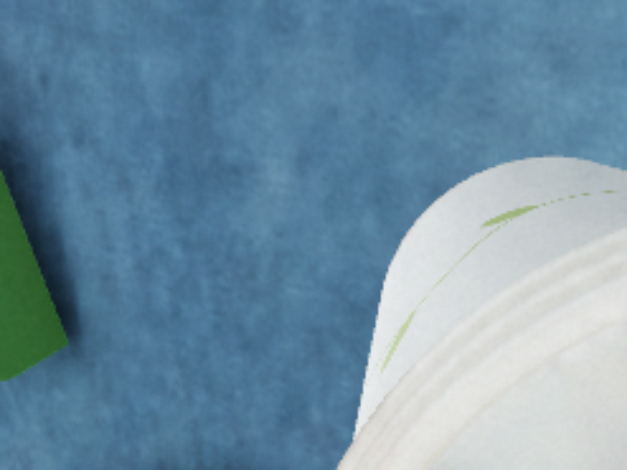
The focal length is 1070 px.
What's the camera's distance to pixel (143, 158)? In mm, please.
Roughly 266 mm.
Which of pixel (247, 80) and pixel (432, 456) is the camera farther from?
Pixel (247, 80) lies farther out.
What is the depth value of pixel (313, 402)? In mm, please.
Its depth is about 266 mm.
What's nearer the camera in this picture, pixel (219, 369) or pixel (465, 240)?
I'd say pixel (465, 240).
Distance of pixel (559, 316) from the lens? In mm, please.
The depth is 66 mm.
